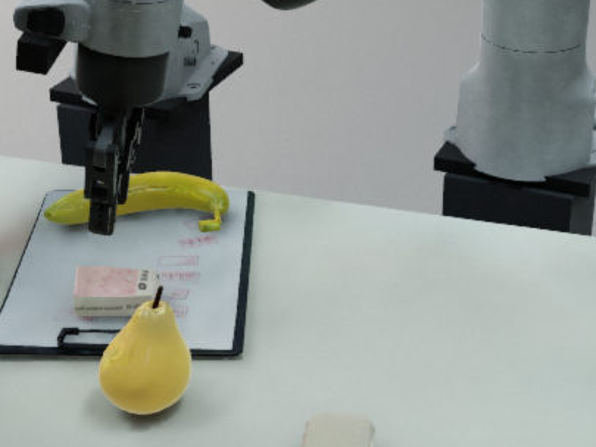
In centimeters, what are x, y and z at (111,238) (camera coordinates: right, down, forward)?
(-18.6, 1.5, 128.5)

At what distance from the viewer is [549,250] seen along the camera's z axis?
127.0cm

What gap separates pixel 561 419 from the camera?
3.404ft

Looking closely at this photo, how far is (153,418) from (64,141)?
65.3 cm

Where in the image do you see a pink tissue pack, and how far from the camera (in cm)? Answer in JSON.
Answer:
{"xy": [119, 287], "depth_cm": 115.3}

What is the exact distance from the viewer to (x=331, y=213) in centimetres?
133.8

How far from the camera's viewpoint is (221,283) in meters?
1.21

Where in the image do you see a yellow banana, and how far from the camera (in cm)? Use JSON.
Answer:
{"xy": [193, 193], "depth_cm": 132.0}

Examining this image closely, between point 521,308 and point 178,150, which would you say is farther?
point 178,150

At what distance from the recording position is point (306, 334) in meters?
1.15

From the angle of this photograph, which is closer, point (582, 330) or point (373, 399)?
point (373, 399)

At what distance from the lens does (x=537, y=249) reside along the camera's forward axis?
127.2 centimetres

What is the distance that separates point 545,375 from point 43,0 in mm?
512

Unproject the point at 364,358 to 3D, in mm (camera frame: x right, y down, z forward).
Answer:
(56, 115, 1113)

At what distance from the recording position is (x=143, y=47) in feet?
3.32

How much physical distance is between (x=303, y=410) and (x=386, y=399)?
69mm

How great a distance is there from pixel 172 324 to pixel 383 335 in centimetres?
21.0

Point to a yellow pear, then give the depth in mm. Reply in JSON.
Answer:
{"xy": [156, 340], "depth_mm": 1014}

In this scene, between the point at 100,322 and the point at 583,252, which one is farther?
the point at 583,252

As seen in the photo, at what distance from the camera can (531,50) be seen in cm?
132.6
